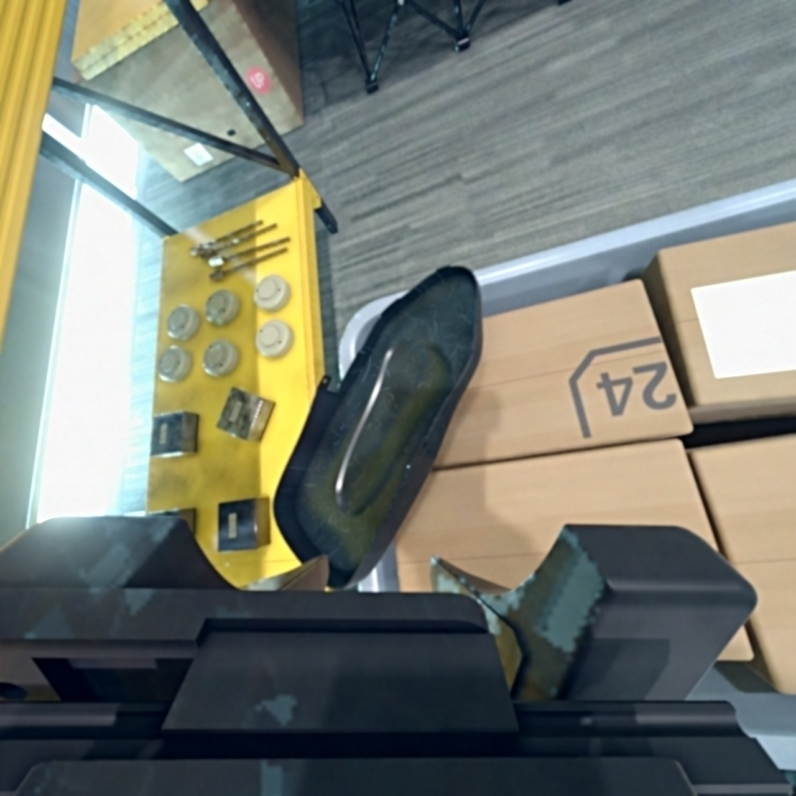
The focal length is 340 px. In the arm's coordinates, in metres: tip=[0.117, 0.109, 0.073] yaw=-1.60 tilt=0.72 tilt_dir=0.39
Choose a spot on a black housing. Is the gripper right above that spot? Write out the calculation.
Black housing: pixel (355, 515)
Spot straight below the gripper: (445, 516)
Error right in the image ≈ -0.093 m
Error up in the image ≈ -0.006 m
Image right, in the arm's axes = (cos(yaw), sin(yaw)) = (cos(-1.60), sin(-1.60)) = (-0.029, -1.000)
Image up, in the arm's axes = (-sin(yaw), cos(yaw)) = (1.000, -0.029)
Move = error right × image right + error up × image up = -0.093 × (-0.029, -1.000) + (-0.006) × (1.000, -0.029) = (-0.003, 0.093) m
Target = tip + move = (0.117, 0.109) + (-0.003, 0.093) = (0.114, 0.202) m
Length of the move = √((-0.003)² + 0.093²) = 0.093 m
Lined up (within 0.02 m)? 0.093 ≥ 0.02, so no
